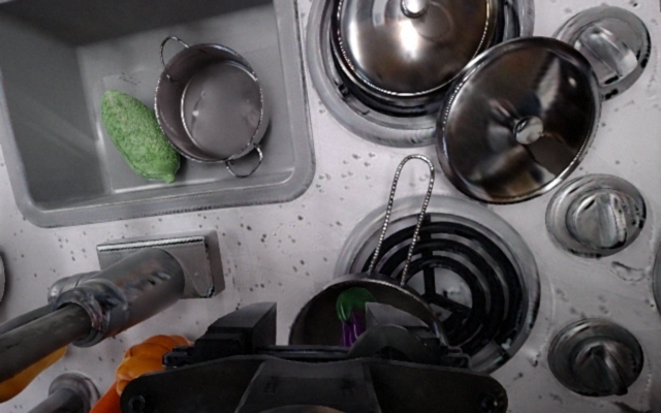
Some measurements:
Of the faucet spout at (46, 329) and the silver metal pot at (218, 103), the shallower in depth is the faucet spout.
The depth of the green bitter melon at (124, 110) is 25.9 centimeters.
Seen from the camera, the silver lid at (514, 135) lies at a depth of 16.9 centimeters.
